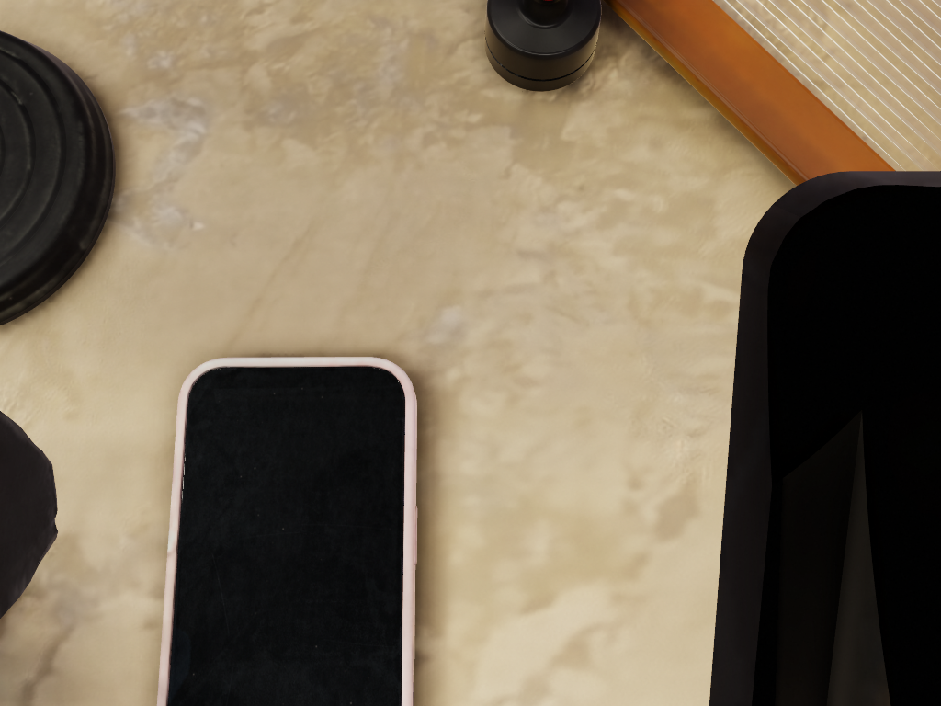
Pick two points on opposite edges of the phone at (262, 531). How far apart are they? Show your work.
Real size ≈ 7.6 cm
Opposite edges: (169, 531), (416, 531)
Size in pixels = 416 − 169 = 247 px
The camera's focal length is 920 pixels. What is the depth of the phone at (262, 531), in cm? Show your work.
Distance = focal length × real size / size in pixels = 920 × 7.6 / 247 = 28.3 cm
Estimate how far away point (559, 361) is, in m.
0.309
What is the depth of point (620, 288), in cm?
31.5
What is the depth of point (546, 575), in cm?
29.2
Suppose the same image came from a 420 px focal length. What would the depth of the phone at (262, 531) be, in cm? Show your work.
Distance = focal length × real size / size in pixels = 420 × 7.6 / 247 = 12.9 cm
